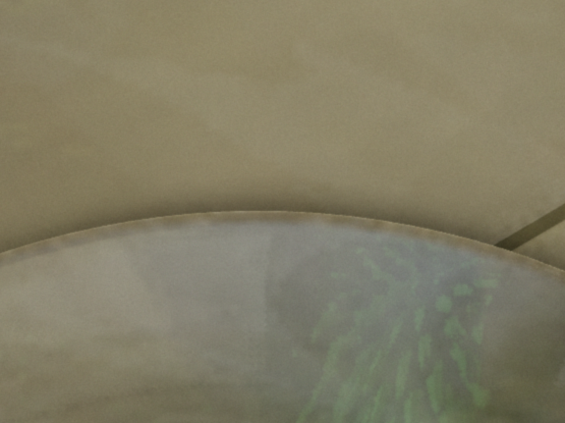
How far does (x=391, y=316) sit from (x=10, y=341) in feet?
0.176

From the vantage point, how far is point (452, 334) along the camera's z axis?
0.484 feet

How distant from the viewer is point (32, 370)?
0.511ft

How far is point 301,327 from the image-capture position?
0.152 m

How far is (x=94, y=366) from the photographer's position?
0.514 ft

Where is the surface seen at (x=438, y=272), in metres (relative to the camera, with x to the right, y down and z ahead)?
(0.021, 0.008, 0.141)

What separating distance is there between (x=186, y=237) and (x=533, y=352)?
51mm

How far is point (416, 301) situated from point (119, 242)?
0.135 ft

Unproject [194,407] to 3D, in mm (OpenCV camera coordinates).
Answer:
(-13, 30, 161)

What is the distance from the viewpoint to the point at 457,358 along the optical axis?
15.0cm

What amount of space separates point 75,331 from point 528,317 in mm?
64

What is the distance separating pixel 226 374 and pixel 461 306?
0.123 ft

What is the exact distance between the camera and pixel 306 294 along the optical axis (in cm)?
14.8

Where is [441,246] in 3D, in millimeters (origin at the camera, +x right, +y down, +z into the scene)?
(21, 5, 138)

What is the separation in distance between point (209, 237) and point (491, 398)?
4.8 centimetres

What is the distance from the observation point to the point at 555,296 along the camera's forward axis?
0.454 ft

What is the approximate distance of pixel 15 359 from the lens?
154mm

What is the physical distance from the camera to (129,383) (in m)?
0.159
